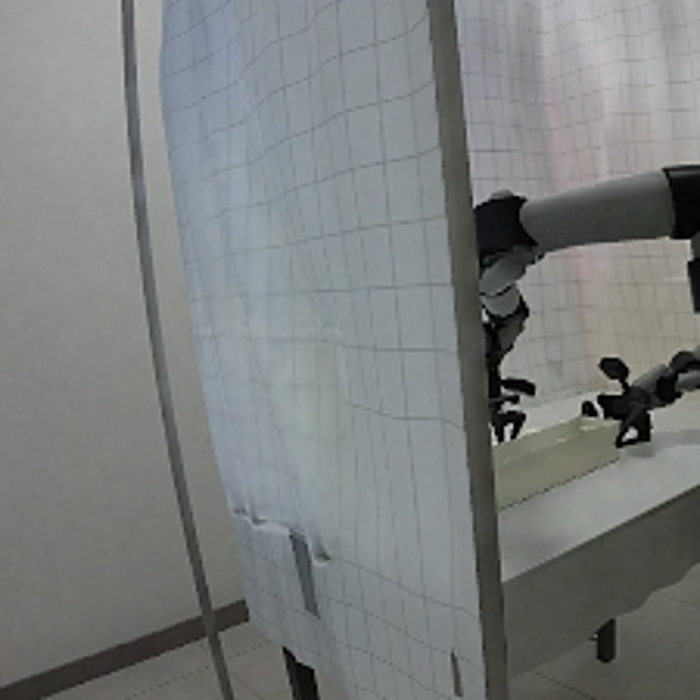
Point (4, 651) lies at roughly 1.91 m from the camera.
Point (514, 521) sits 0.96 m from the camera.
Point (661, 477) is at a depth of 1.06 m.
